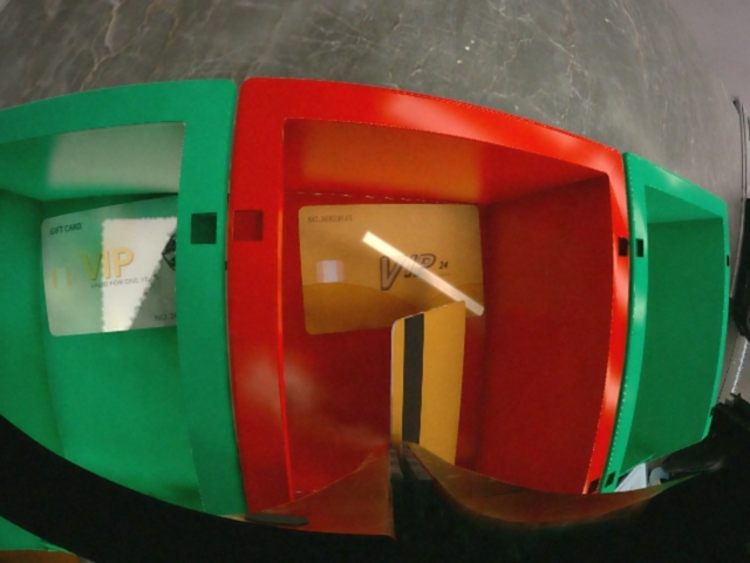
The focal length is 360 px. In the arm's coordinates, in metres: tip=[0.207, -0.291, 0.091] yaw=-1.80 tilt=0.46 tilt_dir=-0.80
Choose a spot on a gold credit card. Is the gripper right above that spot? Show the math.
Gold credit card: pixel (402, 259)
Where the gripper would land: (350, 378)
Offset right in the image ≈ 0.024 m
Offset up in the image ≈ 0.053 m
Image right, in the arm's axes = (cos(yaw), sin(yaw)) = (cos(-1.80), sin(-1.80)) = (-0.227, -0.974)
Image up, in the arm's axes = (-sin(yaw), cos(yaw)) = (0.974, -0.227)
Move = offset right × image right + offset up × image up = 0.024 × (-0.227, -0.974) + 0.053 × (0.974, -0.227) = (0.046, -0.035) m
New position = tip + move = (0.207, -0.291) + (0.046, -0.035) = (0.253, -0.326) m
Length of the move = √(0.046² + (-0.035)²) = 0.058 m
Lined up (within 0.02 m)? 0.058 ≥ 0.02, so no
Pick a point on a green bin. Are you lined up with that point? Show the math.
Green bin: pixel (699, 297)
Where the gripper would land: (350, 378)
Offset right in the image ≈ 0.191 m
Offset up in the image ≈ 0.034 m
Image right, in the arm's axes = (cos(yaw), sin(yaw)) = (cos(-1.80), sin(-1.80)) = (-0.227, -0.974)
Image up, in the arm's axes = (-sin(yaw), cos(yaw)) = (0.974, -0.227)
Move = offset right × image right + offset up × image up = 0.191 × (-0.227, -0.974) + 0.034 × (0.974, -0.227) = (-0.010, -0.194) m
New position = tip + move = (0.207, -0.291) + (-0.010, -0.194) = (0.197, -0.485) m
Length of the move = √((-0.010)² + (-0.194)²) = 0.194 m
Lined up (within 0.02 m)? 0.194 ≥ 0.02, so no
